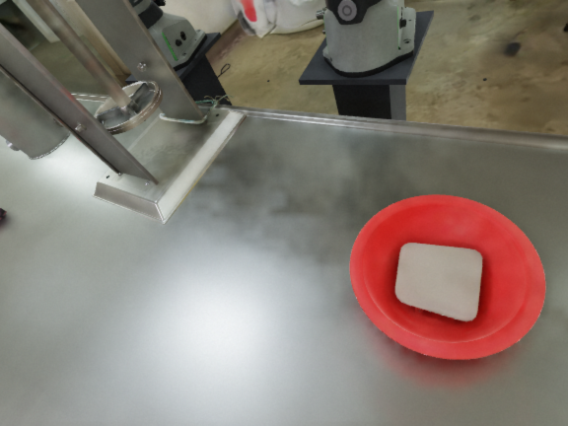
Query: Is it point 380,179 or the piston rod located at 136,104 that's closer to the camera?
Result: Point 380,179.
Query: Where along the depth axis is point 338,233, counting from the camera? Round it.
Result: 44 cm.
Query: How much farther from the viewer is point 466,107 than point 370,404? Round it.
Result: 122 cm.
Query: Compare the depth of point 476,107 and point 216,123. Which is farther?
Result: Point 476,107.
